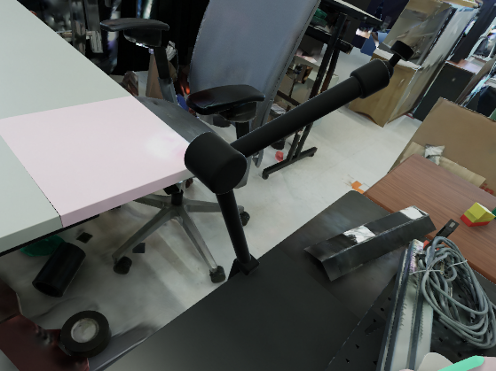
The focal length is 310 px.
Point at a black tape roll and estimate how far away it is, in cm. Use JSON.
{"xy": [90, 331], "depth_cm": 106.9}
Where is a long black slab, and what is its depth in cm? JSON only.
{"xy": [414, 225], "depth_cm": 58.3}
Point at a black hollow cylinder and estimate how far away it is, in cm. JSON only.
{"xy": [54, 286], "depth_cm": 110.8}
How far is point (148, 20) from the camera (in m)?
1.15
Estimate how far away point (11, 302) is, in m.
1.08
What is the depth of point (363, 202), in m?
0.62
